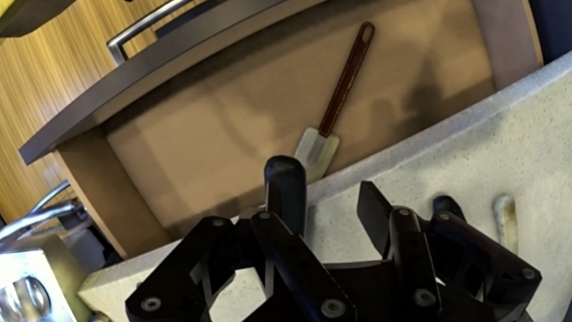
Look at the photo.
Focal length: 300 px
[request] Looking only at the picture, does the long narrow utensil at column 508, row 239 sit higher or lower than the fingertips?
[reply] The long narrow utensil at column 508, row 239 is lower in the picture.
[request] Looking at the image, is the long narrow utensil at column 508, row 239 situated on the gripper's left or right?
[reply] right
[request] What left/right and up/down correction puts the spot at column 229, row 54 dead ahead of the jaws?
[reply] 79 mm to the left and 83 mm up, roughly.
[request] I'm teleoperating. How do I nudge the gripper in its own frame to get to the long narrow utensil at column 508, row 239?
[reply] In the gripper frame, the offset from the fingertips to the long narrow utensil at column 508, row 239 is 225 mm to the right, 84 mm down and 43 mm forward.
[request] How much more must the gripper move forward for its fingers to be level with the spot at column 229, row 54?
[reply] 242 mm in the pointing direction.
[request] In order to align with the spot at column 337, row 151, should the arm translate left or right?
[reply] Right!
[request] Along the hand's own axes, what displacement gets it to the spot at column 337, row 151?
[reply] The TCP reaches the spot at column 337, row 151 after a tool-frame translation of 70 mm to the right, 50 mm down and 243 mm forward.
